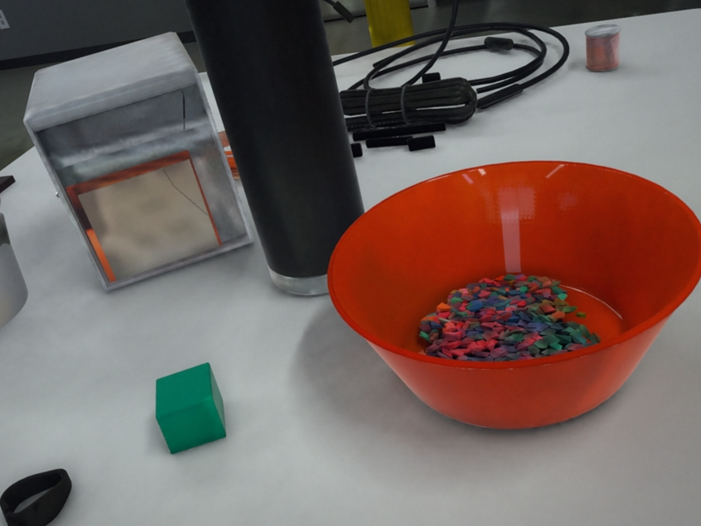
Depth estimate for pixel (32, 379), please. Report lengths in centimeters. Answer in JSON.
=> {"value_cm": 44.9}
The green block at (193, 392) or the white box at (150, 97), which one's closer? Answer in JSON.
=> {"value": "green block"}
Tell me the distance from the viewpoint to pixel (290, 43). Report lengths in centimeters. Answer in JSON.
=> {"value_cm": 38.0}
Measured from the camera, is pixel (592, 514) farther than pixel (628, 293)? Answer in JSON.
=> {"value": false}
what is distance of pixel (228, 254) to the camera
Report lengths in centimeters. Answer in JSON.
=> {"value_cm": 53.3}
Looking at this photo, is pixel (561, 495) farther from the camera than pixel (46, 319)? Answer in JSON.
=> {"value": false}
